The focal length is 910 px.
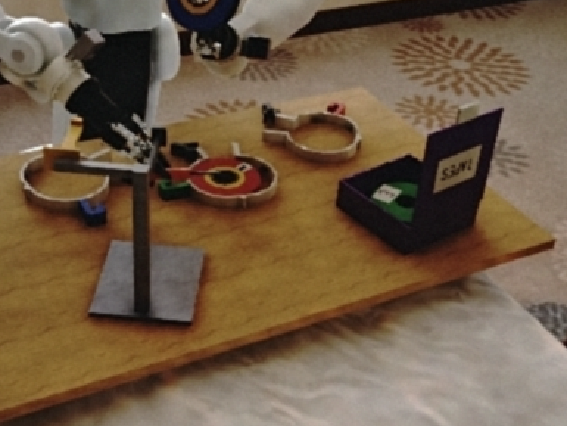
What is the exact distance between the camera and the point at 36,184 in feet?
5.21

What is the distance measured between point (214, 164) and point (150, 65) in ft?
1.28

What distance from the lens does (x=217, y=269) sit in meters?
1.43

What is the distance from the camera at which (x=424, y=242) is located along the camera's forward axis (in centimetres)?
152.5

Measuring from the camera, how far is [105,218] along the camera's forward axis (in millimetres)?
1506

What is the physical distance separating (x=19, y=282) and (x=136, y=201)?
0.932ft

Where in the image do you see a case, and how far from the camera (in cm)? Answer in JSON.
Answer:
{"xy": [455, 190], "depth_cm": 150.1}

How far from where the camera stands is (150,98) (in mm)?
2033

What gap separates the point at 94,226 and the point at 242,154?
354 millimetres

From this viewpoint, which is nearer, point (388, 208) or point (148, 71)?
point (388, 208)

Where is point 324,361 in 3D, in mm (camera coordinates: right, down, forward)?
(63, 228, 1389)

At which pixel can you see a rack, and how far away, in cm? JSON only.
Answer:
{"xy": [140, 297], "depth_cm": 130.0}

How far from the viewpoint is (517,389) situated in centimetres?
135.8

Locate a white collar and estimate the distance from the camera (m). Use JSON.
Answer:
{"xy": [268, 112], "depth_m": 1.843}

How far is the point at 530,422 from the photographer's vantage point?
1.31 meters

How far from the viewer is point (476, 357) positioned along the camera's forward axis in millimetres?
1411

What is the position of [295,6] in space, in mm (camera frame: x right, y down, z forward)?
(22, -396, 1782)

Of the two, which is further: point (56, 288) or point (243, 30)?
point (243, 30)

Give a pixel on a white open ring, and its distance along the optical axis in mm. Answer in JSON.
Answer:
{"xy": [208, 198], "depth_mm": 1568}

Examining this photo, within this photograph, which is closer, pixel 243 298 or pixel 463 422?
pixel 463 422

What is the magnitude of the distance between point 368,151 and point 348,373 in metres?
0.55
